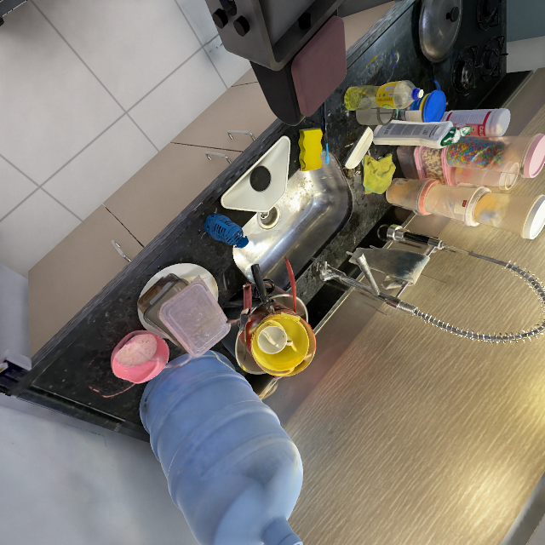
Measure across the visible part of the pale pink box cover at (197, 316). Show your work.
True size ≈ 12.8 cm
Opposite edges: (174, 336), (217, 301)
Apparent size = √((217 − 174)² + (336 − 301)²) = 55 px
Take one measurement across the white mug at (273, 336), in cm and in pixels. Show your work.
True size ≈ 8.8 cm
Opposite edges: (258, 347), (284, 329)
Apparent size = √((284 − 258)² + (347 − 329)²) = 32 px
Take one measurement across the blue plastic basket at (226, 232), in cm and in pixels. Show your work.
True size ≈ 4.9 cm
Opposite edges: (222, 240), (231, 222)
Apparent size = √((231 − 222)² + (240 − 222)²) = 20 px
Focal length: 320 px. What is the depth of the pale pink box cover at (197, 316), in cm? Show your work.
Distance = focal length × true size ÷ apparent size = 320 × 12.8 ÷ 55 = 74.5 cm
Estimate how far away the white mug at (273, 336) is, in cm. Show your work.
Distance = focal length × true size ÷ apparent size = 320 × 8.8 ÷ 32 = 88.0 cm
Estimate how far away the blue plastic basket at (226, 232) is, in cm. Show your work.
Distance = focal length × true size ÷ apparent size = 320 × 4.9 ÷ 20 = 78.4 cm
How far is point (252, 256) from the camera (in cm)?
114.0
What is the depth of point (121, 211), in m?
1.170
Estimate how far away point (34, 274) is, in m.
1.223
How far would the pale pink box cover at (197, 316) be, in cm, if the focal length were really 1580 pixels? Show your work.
Distance = focal length × true size ÷ apparent size = 1580 × 12.8 ÷ 55 = 367.7 cm
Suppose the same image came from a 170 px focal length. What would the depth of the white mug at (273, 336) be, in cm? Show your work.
Distance = focal length × true size ÷ apparent size = 170 × 8.8 ÷ 32 = 46.8 cm
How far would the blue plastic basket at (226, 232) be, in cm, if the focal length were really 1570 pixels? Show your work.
Distance = focal length × true size ÷ apparent size = 1570 × 4.9 ÷ 20 = 384.7 cm
